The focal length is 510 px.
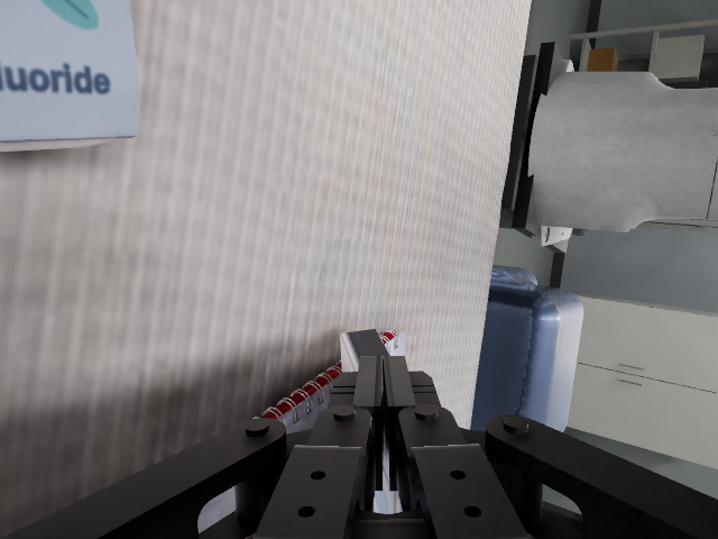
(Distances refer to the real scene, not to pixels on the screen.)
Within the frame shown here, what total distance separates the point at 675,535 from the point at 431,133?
253 millimetres

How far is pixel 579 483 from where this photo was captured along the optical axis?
3.43 inches

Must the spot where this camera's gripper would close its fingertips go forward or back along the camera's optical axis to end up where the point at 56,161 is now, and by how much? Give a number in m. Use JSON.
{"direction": "back", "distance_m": 0.023}

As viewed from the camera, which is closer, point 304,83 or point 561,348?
point 304,83

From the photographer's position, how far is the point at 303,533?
6.9cm

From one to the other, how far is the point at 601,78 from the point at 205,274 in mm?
440

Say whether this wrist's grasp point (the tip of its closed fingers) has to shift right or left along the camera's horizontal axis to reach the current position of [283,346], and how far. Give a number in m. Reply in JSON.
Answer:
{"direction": "left", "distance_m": 0.039}

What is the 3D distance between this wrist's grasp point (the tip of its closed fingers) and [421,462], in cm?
6.6

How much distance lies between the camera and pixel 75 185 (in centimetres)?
13.2

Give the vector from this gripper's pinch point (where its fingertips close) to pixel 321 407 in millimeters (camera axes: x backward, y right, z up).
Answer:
(-69, -23, -22)

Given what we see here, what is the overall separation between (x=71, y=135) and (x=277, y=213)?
0.330 ft

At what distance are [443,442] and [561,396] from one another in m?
0.59

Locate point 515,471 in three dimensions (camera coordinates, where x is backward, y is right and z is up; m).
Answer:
(-0.100, 0.031, -0.040)

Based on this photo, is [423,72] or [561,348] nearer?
[423,72]

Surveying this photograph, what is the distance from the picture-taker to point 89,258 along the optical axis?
5.40 inches

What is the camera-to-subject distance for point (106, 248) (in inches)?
5.54

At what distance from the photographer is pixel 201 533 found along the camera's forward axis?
10.5cm

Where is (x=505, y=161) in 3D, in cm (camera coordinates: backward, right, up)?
(-41.8, 12.1, 8.9)

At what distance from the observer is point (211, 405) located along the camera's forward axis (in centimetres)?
18.2

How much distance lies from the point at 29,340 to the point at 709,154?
45.7 centimetres

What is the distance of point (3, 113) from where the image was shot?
8.9 cm

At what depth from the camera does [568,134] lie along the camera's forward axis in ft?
1.45

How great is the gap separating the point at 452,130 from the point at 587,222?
21.5 cm

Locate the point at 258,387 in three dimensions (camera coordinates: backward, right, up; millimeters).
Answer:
(-201, -40, -47)

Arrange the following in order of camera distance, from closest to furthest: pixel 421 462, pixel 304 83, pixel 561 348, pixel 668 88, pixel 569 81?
pixel 421 462
pixel 304 83
pixel 668 88
pixel 569 81
pixel 561 348

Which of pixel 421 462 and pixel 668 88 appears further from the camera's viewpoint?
pixel 668 88

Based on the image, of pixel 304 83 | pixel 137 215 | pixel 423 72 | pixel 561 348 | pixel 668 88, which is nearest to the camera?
pixel 137 215
